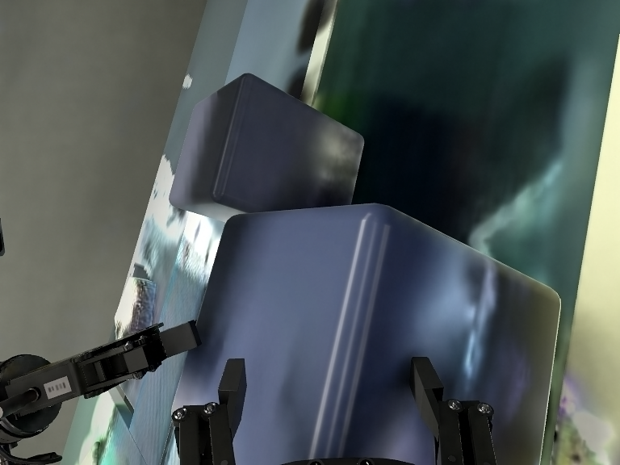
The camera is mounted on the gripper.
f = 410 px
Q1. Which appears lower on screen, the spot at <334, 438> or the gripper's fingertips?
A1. the spot at <334, 438>

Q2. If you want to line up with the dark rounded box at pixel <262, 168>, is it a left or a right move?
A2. left

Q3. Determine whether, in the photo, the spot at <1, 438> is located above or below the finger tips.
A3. below

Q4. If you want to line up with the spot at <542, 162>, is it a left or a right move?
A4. right

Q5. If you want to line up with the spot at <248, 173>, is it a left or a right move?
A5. left

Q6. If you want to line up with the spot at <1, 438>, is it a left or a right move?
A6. left

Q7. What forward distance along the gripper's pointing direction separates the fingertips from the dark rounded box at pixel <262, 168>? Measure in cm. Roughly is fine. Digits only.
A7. 30

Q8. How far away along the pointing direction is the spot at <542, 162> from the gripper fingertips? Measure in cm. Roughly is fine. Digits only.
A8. 20

